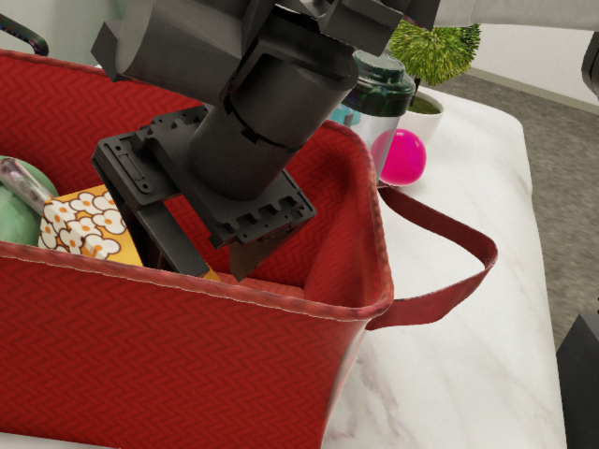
1. The point at [20, 36] — depth? Use centimeters.
129.6 cm
2. Which of these two is further from the camera: the point at [160, 307], the point at [579, 308]?
the point at [579, 308]
3. From the camera's point of view, how much farther is the point at [470, 389] than the point at [186, 354]? Use centimeters.
18.7 cm
4. Quick check: how far is the point at [574, 439] from the point at [160, 307]? Use centimeters.
53.9 cm
5. From the camera, how far is the point at [0, 383]? Use centimeters.
42.7 cm
6. Find the distance between the point at [574, 439] and the camera. Use centimeters.
72.6 cm
7. How far do you reckon the point at [470, 389] is from the point at [20, 36]? Use centimeters.
109.8 cm
